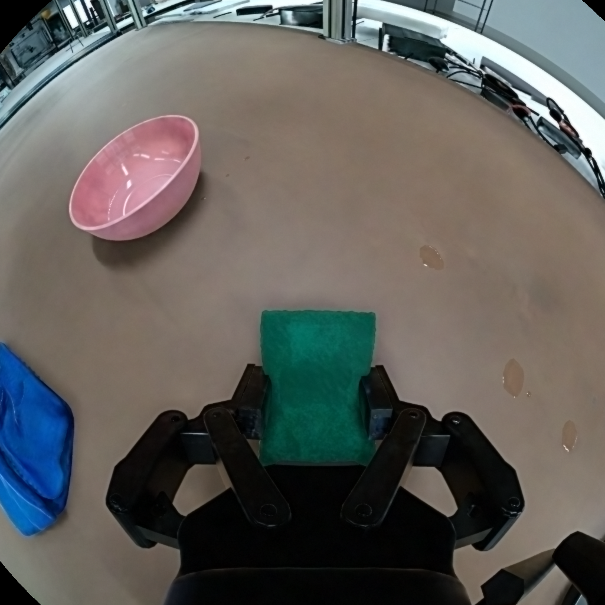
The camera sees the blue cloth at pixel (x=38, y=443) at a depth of 0.142 metres.
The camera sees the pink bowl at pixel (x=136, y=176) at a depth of 0.239 metres.
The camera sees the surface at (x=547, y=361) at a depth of 0.169 metres.
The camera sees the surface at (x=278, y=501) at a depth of 0.064 metres.
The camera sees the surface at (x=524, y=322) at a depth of 0.182 metres.
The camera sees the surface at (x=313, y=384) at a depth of 0.151 metres.
